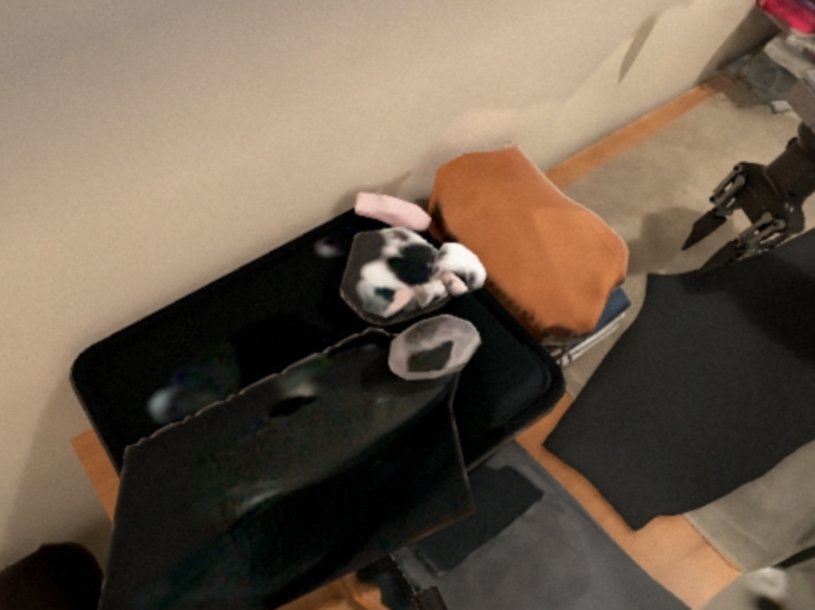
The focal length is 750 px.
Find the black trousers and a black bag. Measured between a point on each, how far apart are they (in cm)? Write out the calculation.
Black trousers: at (767, 324), depth ≈ 83.3 cm
Black bag: at (283, 486), depth ≈ 53.1 cm
Gap across the image ≈ 53.0 cm
Depth gap = 83.3 − 53.1 = 30.2 cm
Distance = √(gap across the image² + depth gap²) = √(53.0² + 30.2²) = 61.0 cm
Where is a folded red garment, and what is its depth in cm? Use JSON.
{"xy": [803, 18], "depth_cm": 95.8}
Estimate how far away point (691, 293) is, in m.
0.859
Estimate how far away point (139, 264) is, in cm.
64.0
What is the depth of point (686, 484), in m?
0.722
